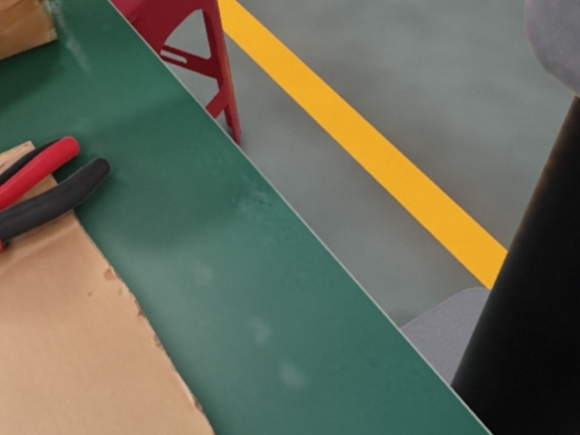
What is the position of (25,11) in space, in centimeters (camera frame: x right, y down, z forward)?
(-18.6, -14.5, 52.3)

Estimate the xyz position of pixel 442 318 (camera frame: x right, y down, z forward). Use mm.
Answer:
(206, 137, 1031)

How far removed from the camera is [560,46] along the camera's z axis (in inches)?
13.41

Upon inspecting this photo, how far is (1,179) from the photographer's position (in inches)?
17.60

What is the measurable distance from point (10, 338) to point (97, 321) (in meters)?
0.045

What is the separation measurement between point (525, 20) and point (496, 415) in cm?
30.4

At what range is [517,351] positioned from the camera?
0.495 metres

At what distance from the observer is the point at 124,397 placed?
14.66 inches

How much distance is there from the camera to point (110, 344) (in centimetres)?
39.1

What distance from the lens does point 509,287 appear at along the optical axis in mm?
488

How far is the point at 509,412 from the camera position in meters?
0.535

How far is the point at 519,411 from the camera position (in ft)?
1.723

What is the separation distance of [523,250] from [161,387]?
23.2 cm

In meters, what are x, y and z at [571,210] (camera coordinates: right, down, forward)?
(0.148, -0.004, 0.403)

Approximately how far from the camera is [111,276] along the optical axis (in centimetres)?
41.8
